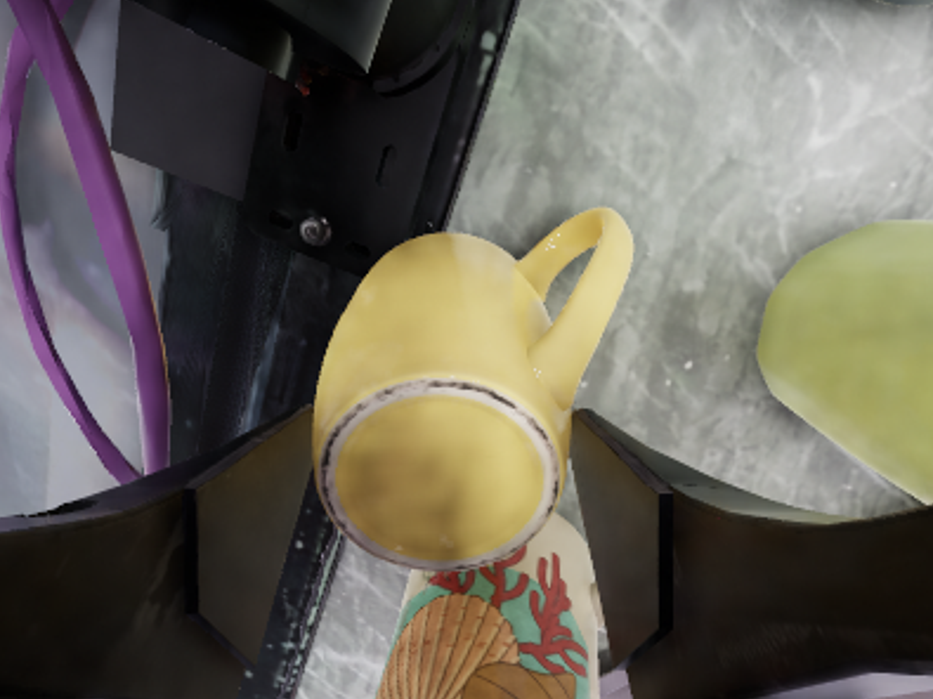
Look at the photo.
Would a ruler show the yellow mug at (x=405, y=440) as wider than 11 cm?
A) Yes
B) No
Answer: B
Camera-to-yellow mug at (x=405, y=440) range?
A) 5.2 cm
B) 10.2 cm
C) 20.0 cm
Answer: B
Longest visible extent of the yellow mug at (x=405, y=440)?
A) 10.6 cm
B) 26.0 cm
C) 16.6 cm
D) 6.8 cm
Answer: A
